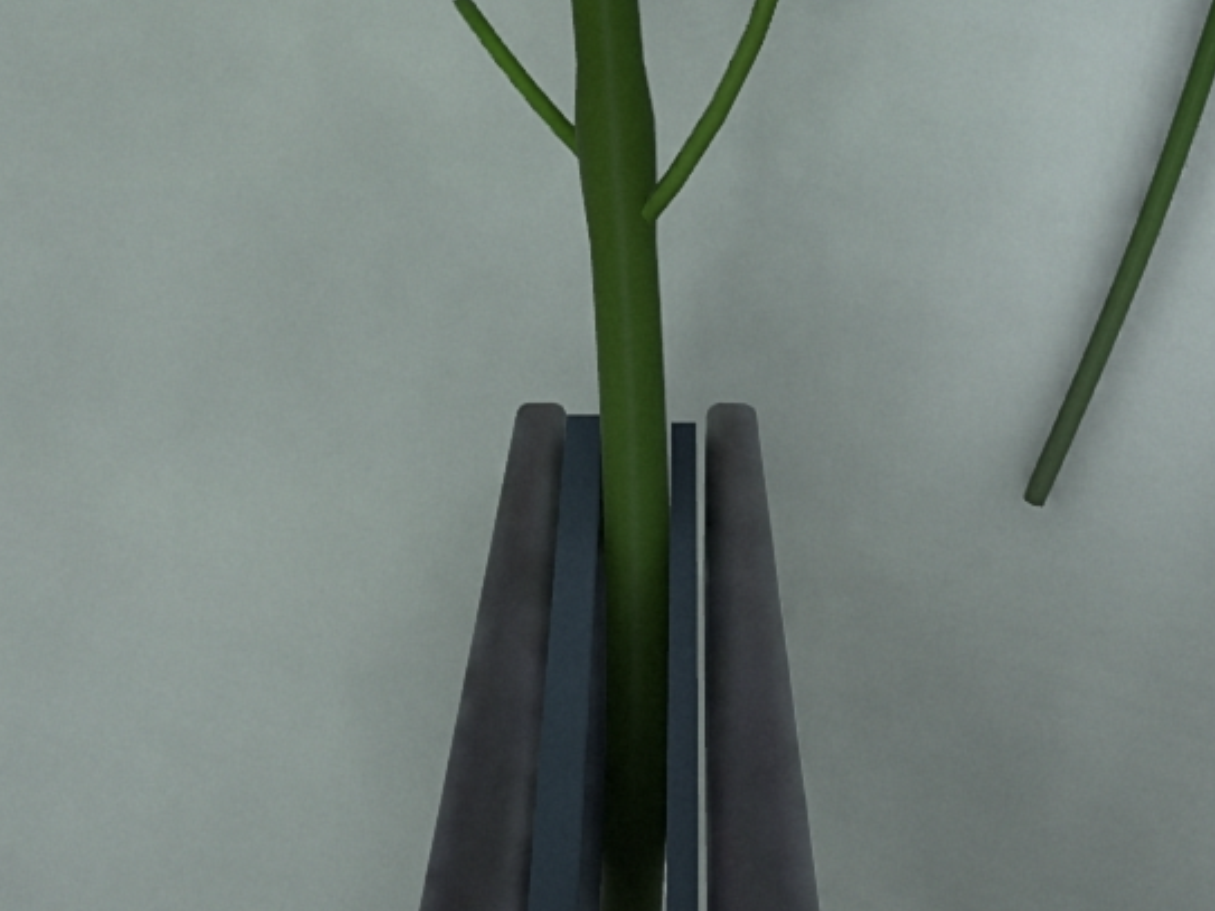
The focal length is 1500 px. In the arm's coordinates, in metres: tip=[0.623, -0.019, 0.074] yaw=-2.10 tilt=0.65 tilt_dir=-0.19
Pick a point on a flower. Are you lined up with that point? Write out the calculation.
Flower: pixel (1166, 175)
Spot straight below the gripper: (864, 277)
Offset right in the picture ≈ 0.050 m
Offset up in the picture ≈ 0.019 m
Picture right, in the arm's axes = (cos(yaw), sin(yaw)) = (cos(-2.10), sin(-2.10)) = (-0.505, -0.863)
Picture up, in the arm's axes = (-sin(yaw), cos(yaw)) = (0.863, -0.505)
Move = offset right · picture right + offset up · picture up = 0.050 · (-0.505, -0.863) + 0.019 · (0.863, -0.505) = (-0.009, -0.053) m
New position = tip + move = (0.623, -0.019) + (-0.009, -0.053) = (0.614, -0.072) m
Distance to move = √((-0.009)² + (-0.053)²) = 0.054 m
Lined up (within 0.02 m)? 0.054 ≥ 0.02, so no
